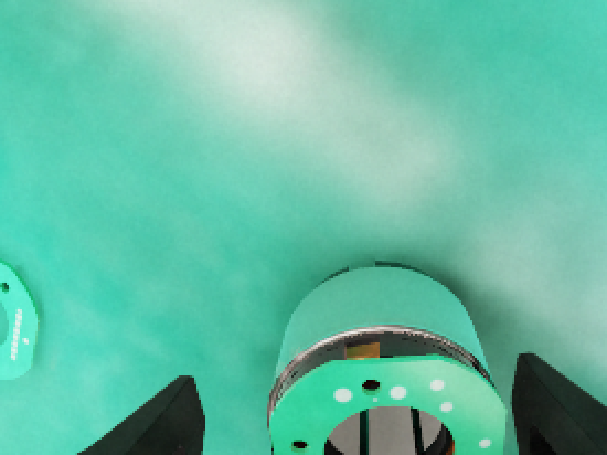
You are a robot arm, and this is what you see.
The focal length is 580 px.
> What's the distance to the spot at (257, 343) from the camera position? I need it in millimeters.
141 millimeters
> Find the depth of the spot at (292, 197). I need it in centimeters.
12.8 centimeters
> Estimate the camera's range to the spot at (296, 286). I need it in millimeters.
135 millimeters
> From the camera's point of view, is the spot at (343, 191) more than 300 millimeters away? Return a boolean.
false
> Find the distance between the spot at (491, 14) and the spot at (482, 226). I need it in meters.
0.047 meters
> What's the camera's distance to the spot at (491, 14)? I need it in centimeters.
11.1 centimeters
